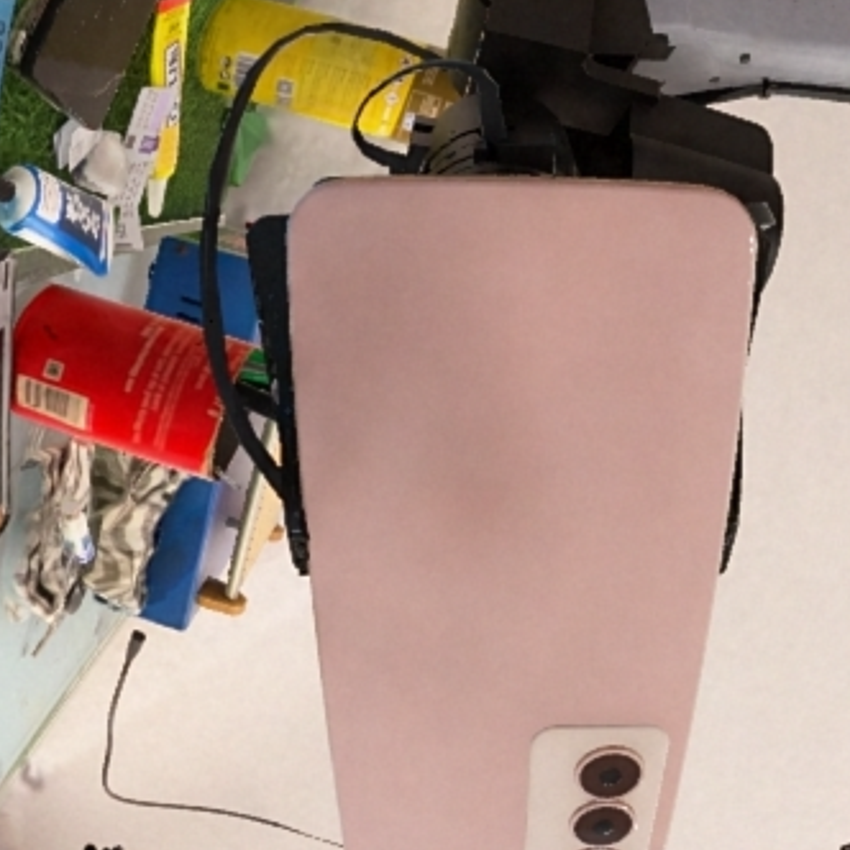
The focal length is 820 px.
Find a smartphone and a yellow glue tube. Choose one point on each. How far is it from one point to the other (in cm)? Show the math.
Smartphone: pixel (477, 451), depth ≈ 13.4 cm
Yellow glue tube: pixel (172, 42), depth ≈ 36.0 cm
Offset across the image ≈ 26.9 cm
Depth offset = 36.0 − 13.4 = 22.6 cm
Distance = √(offset across the image² + depth offset²) = √(26.9² + 22.6²) = 35.1 cm
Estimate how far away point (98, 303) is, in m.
0.35
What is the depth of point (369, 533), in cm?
14.0
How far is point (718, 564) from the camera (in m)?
0.14
